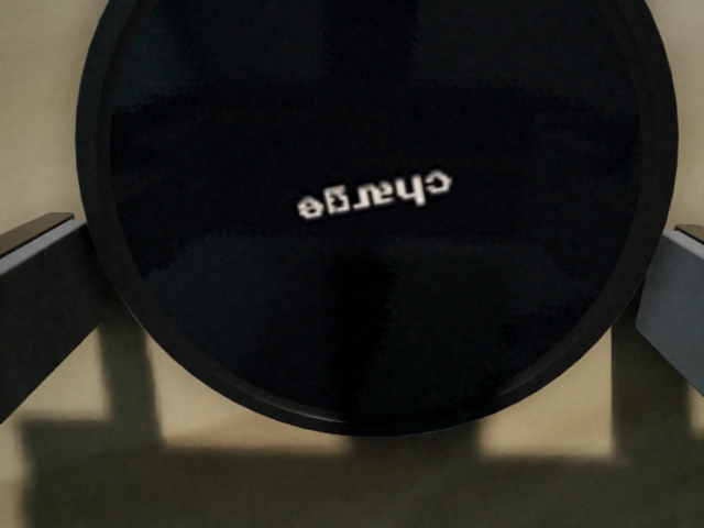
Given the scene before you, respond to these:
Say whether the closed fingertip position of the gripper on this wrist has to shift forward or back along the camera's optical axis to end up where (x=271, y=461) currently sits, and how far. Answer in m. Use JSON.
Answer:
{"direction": "forward", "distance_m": 0.026}

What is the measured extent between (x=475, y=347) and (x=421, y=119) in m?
0.038

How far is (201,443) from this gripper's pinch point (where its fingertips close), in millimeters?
56

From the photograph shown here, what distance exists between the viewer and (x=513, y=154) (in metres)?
0.078

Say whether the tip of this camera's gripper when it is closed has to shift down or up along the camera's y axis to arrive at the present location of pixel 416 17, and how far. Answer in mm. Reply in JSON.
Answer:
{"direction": "up", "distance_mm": 34}

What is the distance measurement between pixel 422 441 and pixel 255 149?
0.070m

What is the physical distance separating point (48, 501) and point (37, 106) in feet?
0.282

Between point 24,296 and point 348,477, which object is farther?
point 348,477

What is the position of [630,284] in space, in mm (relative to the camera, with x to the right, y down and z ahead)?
(43, 3, 84)

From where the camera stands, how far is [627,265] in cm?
8.3

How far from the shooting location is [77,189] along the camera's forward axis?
0.096 metres

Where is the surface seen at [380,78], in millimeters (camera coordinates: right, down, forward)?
(4, -25, 74)

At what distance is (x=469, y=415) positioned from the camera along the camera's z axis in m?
0.093

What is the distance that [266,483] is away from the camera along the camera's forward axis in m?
0.118

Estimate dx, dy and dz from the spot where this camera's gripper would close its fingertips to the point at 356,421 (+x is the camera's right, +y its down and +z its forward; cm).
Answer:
(-0.2, 2.6, 0.4)

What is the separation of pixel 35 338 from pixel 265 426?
52 mm

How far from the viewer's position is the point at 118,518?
12.2 centimetres

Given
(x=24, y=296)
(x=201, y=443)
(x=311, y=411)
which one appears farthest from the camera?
(x=201, y=443)

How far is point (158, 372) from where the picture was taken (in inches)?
4.28

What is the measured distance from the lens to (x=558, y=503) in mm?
118

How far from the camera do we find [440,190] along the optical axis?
0.080 metres

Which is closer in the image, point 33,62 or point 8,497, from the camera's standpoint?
point 33,62

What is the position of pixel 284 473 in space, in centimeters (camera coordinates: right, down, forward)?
(-1.5, 4.5, 11.7)

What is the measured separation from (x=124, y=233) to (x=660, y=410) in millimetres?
106

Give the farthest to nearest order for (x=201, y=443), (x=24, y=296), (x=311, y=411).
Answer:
(x=201, y=443) > (x=311, y=411) > (x=24, y=296)

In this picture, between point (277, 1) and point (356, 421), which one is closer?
point (277, 1)

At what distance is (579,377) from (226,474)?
76 mm
